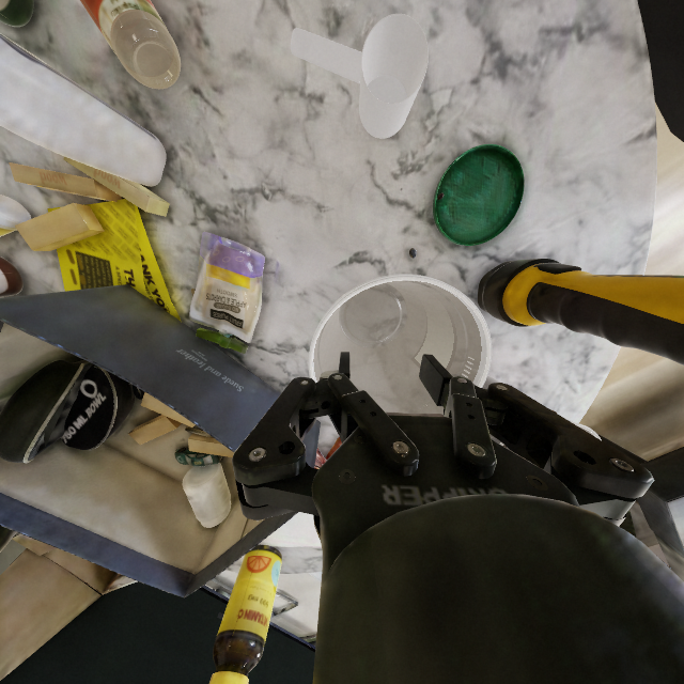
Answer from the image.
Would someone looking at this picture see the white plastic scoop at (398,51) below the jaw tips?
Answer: No.
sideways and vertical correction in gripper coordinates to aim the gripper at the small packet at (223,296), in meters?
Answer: You'd move 0.166 m left and 0.041 m up.
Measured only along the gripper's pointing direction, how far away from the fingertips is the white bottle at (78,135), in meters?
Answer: Estimated 0.022 m.
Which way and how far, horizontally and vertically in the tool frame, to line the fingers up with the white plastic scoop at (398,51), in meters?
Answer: The gripper should go 0.008 m right and 0.229 m up.
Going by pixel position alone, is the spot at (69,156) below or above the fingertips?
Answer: In the photo, the spot at (69,156) is above the fingertips.
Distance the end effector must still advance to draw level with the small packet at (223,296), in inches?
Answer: Approximately 3.1 in.
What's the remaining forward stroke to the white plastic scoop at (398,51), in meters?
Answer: 0.079 m along the approach axis.
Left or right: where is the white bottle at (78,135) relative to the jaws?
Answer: Easy: left.
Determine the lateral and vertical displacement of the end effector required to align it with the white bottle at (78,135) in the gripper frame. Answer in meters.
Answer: To center the white bottle at (78,135) on the tool axis, the gripper moves 0.210 m left and 0.155 m up.
